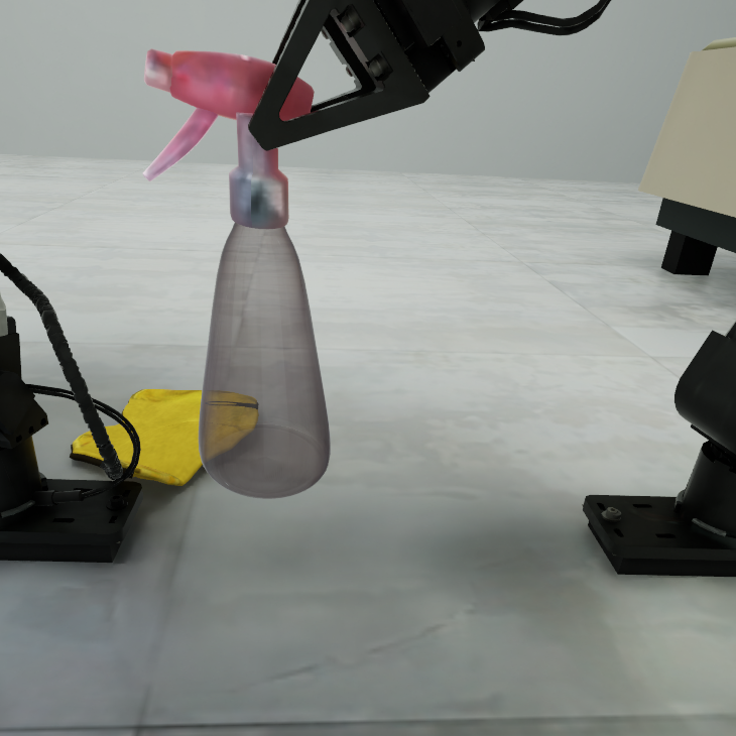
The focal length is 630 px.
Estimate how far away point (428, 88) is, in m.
0.286
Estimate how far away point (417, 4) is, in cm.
25.4
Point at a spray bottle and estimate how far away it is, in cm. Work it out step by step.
Pixel: (247, 401)
Edge pixels: (264, 229), (264, 499)
Apparent size = 499 - 229 = 270 px
True size ≈ 15.9 cm
Depth = focal length * true size / apparent size = 630 * 15.9 / 270 = 37.1 cm
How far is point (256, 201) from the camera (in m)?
0.313
